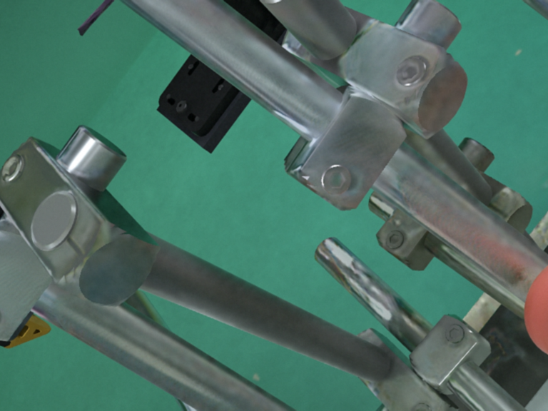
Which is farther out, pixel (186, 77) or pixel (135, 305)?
pixel (186, 77)
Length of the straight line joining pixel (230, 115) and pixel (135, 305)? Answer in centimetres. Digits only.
17.6
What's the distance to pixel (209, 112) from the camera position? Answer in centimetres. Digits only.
61.0
